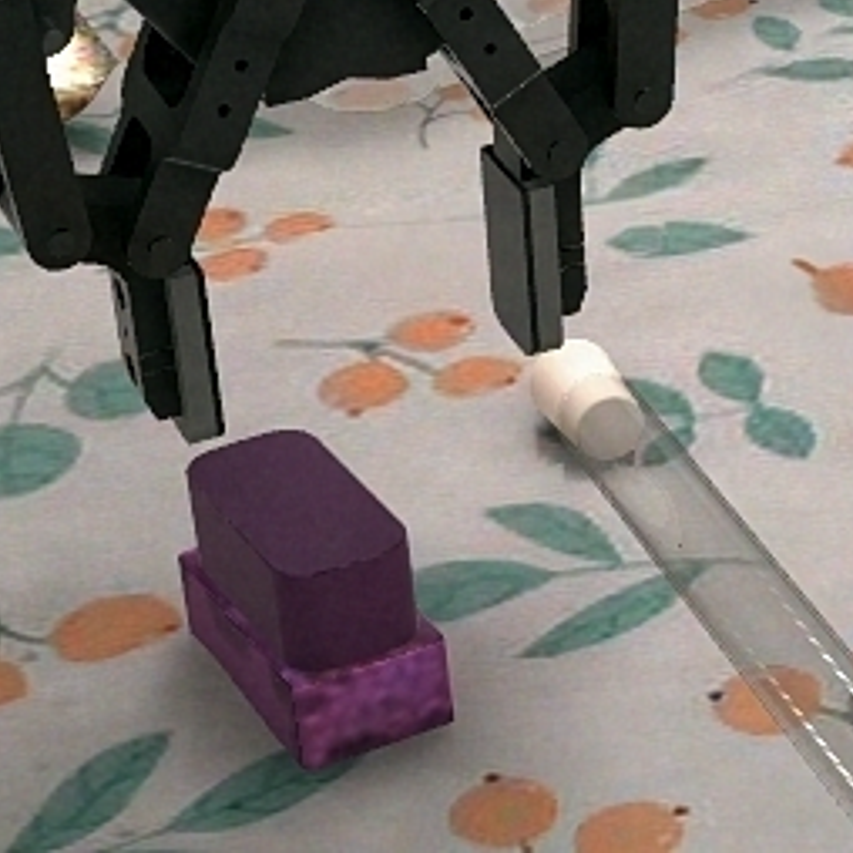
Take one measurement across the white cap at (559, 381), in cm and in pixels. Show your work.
True span ≈ 1.9 cm
Endpoints: (534, 403), (600, 347)
Span in the image = √((600 - 534)² + (403 - 347)²) = 87 px
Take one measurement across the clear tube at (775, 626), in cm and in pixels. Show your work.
True span ≈ 1.9 cm
Endpoints: (732, 663), (808, 600)
Span in the image = √((808 - 732)² + (663 - 600)²) = 99 px
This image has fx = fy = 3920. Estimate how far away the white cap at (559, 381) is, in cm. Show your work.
Distance = focal length × true span / span in the image = 3920 × 1.9 / 87 = 85.6 cm
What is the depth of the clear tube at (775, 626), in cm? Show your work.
Distance = focal length × true span / span in the image = 3920 × 1.9 / 99 = 75.2 cm
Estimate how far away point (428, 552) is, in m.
0.823
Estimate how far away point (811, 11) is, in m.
1.087
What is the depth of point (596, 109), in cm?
74.3
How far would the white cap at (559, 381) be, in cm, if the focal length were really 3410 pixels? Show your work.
Distance = focal length × true span / span in the image = 3410 × 1.9 / 87 = 74.5 cm
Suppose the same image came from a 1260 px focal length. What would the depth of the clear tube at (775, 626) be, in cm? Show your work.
Distance = focal length × true span / span in the image = 1260 × 1.9 / 99 = 24.2 cm
